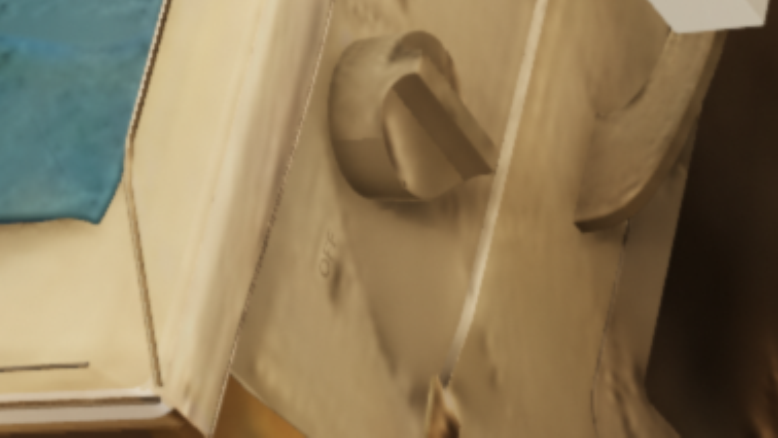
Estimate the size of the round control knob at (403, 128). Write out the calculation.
Actual size ≈ 4.0 cm
Edge pixels: (359, 39), (438, 197)
Size in the image = √((438 − 359)² + (197 − 39)²) = 177 px
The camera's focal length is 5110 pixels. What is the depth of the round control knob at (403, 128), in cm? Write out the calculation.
Depth = focal length × actual size / size in the image = 5110 × 4.0 / 177 = 115.5 cm
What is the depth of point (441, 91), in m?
1.136
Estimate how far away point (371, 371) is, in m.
1.146
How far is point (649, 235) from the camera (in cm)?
125.6
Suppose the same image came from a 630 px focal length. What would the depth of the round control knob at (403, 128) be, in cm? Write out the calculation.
Depth = focal length × actual size / size in the image = 630 × 4.0 / 177 = 14.2 cm
